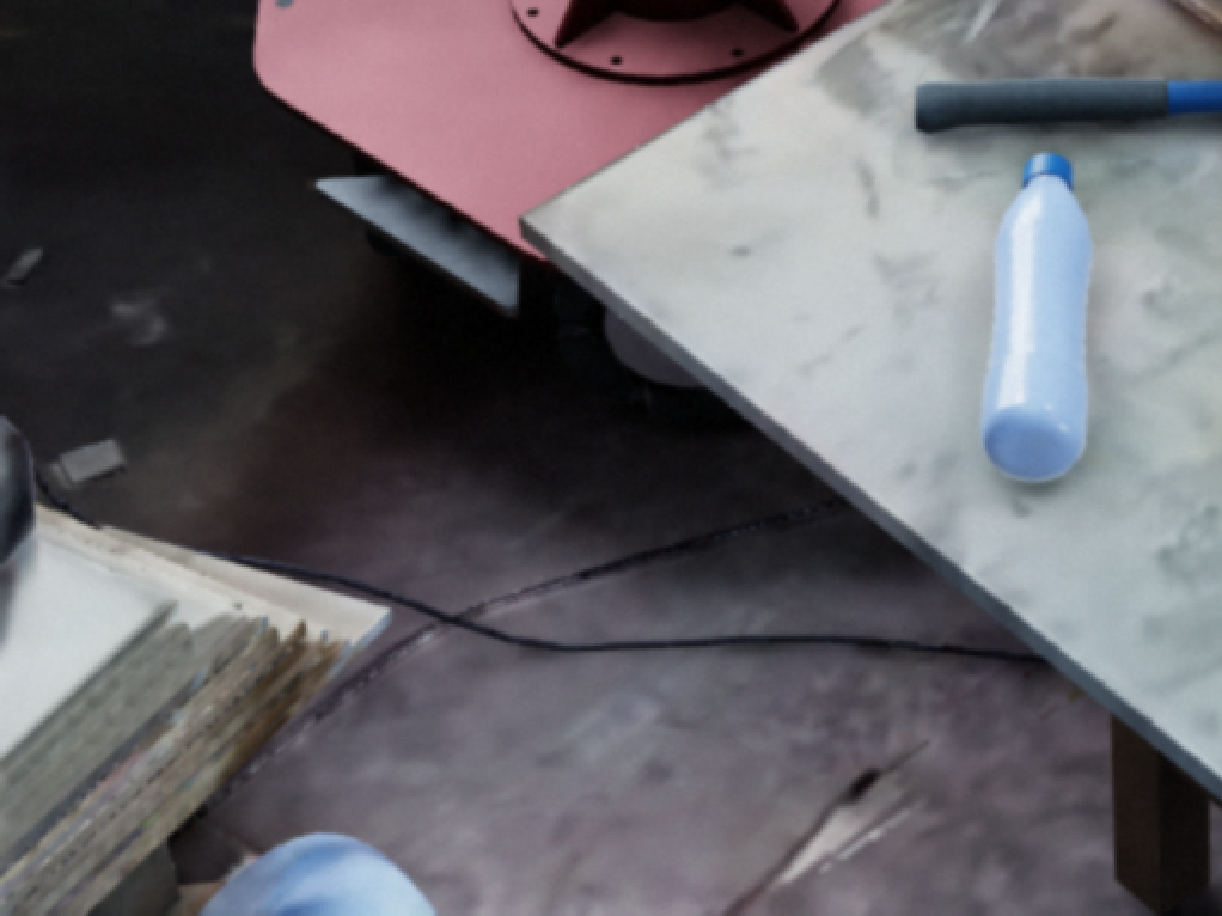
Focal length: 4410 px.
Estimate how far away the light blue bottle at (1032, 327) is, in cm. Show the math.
Physical span ≈ 5.2 cm
Edge pixels: (992, 325), (1085, 331)
Span in the image = √((1085 - 992)² + (331 - 325)²) = 93 px
Distance = focal length · physical span / span in the image = 4410 · 5.2 / 93 = 246.6 cm
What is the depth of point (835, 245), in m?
2.597
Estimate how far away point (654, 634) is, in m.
3.093
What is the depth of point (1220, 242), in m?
2.574
